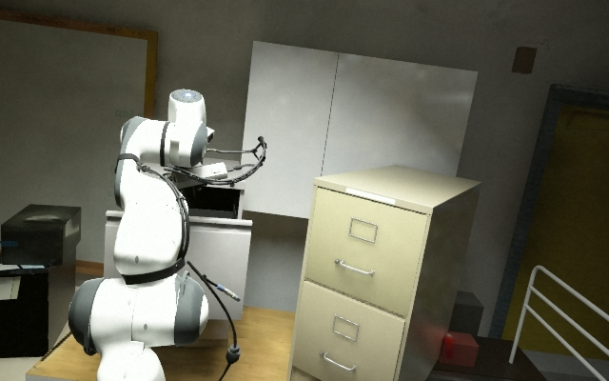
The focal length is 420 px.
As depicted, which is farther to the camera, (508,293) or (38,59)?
(508,293)

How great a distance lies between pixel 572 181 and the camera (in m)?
2.150

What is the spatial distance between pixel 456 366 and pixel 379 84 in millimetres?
1236

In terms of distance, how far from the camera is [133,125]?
896mm

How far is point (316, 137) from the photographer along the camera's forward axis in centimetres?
186.0

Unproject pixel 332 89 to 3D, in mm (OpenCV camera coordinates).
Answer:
(122, -440, 1816)

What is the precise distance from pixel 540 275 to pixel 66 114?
263.9 centimetres

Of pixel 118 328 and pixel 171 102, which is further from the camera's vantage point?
pixel 171 102

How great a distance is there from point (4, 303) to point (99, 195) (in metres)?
0.723

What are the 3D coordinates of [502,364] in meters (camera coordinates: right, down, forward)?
(0.861, 0.753, 1.813)

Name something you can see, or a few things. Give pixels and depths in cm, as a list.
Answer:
- beige filing cabinet (387, 293): 120.4 cm

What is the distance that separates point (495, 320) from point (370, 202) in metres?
1.561

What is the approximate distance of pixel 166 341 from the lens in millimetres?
675

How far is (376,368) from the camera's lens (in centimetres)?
124.2

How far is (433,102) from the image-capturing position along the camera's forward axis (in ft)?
5.973

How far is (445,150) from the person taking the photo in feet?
6.113

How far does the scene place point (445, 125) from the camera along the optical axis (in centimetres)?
184.0

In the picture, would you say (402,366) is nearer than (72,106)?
Yes
